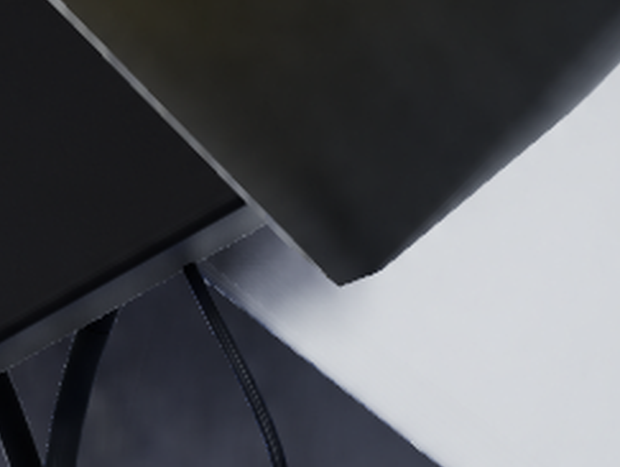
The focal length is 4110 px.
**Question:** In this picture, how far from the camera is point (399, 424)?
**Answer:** 30.8 in

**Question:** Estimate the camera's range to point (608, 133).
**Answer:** 30.9 in

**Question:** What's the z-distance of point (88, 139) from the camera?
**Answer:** 30.8 in

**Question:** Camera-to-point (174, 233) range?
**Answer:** 30.5 in

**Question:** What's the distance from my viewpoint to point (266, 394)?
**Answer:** 33.4 in

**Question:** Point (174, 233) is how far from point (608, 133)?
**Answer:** 3.4 in

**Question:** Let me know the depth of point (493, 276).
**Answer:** 30.9 in

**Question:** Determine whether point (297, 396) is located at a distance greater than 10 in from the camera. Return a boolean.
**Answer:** true

